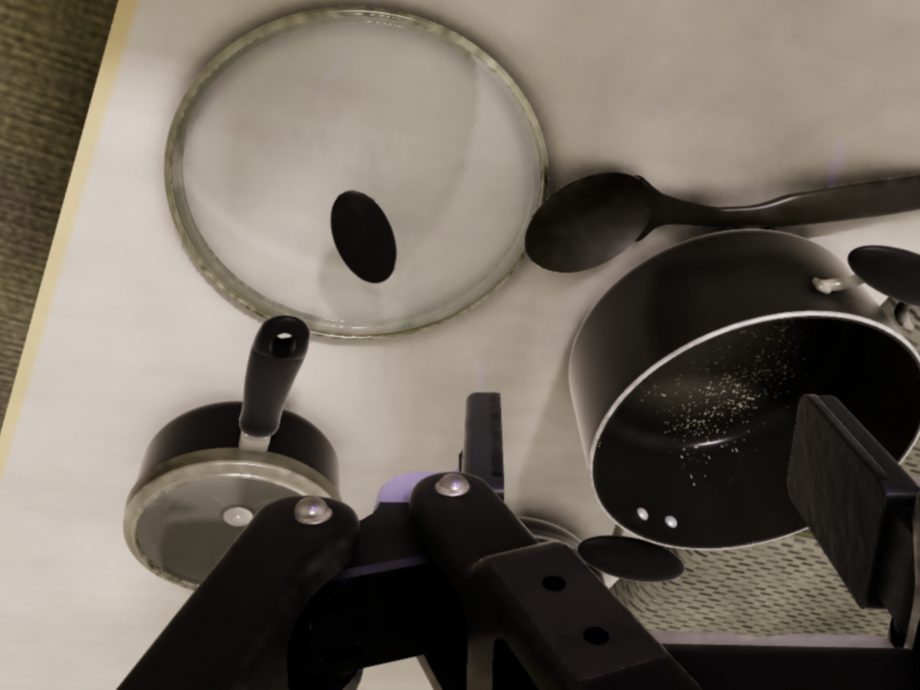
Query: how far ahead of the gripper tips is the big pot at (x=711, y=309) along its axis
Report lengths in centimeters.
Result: 34 centimetres
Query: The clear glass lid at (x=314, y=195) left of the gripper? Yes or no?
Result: Yes
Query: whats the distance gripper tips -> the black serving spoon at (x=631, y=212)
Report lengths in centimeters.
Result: 41 centimetres
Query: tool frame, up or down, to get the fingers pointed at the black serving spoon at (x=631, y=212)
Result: Down
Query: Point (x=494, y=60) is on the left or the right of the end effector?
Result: Left
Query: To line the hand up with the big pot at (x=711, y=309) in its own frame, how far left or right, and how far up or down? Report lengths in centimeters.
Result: 11 centimetres right / 9 centimetres down
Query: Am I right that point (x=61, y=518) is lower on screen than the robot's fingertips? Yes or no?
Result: Yes
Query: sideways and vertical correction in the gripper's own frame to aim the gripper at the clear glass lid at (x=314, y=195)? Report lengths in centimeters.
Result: 13 centimetres left / 2 centimetres down
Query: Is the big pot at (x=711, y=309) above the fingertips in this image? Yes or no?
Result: Yes
